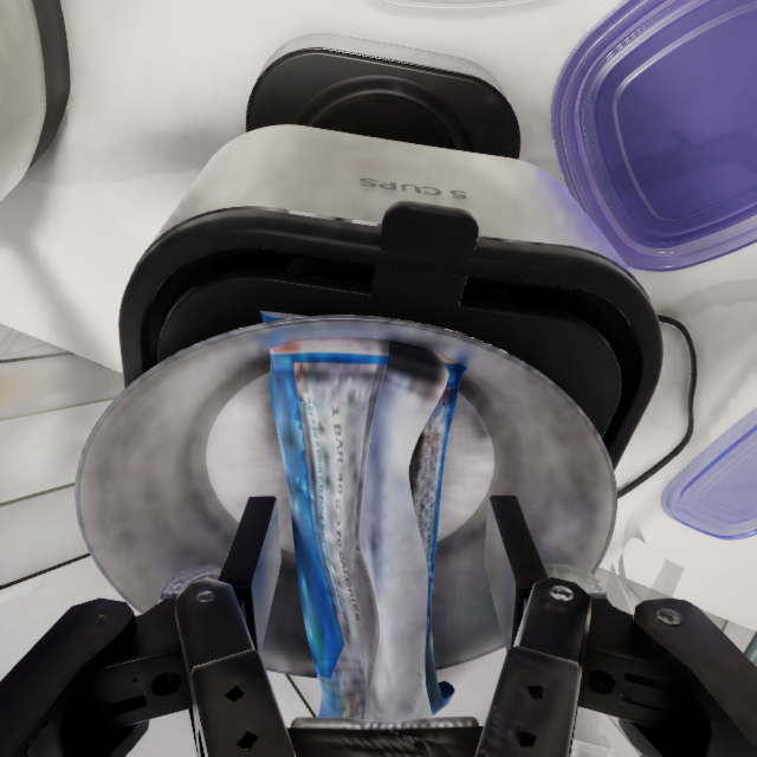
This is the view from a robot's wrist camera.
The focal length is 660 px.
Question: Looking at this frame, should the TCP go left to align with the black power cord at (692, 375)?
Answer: Nope.

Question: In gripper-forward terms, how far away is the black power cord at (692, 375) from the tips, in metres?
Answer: 0.285

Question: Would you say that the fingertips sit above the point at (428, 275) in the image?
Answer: Nope.

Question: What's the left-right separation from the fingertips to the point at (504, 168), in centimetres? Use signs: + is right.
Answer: 3.8

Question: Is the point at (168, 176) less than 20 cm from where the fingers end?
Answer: Nope.

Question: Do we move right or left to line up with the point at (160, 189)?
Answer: left

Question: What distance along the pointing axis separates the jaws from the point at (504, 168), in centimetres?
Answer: 6.1

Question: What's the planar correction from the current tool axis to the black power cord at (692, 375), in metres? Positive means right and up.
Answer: [0.220, -0.064]

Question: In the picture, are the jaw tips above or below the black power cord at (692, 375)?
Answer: Below.

